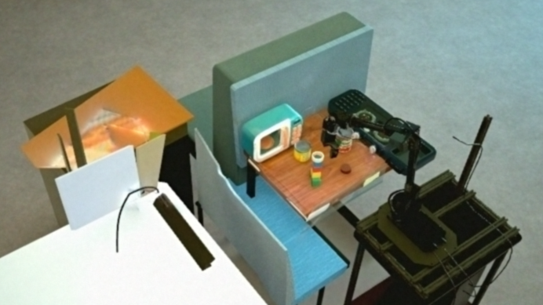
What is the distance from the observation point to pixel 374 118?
245.3cm

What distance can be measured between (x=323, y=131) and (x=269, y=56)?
0.40m

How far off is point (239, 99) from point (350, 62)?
55.0 centimetres

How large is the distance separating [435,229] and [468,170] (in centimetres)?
25.3

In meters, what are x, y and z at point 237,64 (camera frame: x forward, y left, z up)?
(2.259, 0.126, 0.325)

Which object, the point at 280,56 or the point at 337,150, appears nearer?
the point at 337,150

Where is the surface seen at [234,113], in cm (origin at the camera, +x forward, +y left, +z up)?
(224.3, 13.7, 14.4)

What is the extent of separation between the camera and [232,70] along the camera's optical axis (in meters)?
2.24

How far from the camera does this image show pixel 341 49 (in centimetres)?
238.7

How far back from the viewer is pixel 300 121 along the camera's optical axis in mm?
2328

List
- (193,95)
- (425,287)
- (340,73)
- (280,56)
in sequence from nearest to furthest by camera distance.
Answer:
(425,287)
(280,56)
(340,73)
(193,95)

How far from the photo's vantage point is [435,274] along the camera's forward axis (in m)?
2.05

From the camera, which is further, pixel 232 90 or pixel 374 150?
pixel 374 150

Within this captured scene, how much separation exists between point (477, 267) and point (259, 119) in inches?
36.35

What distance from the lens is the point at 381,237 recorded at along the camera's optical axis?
2.15m

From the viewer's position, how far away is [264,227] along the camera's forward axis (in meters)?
1.99

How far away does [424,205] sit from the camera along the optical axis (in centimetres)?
225.5
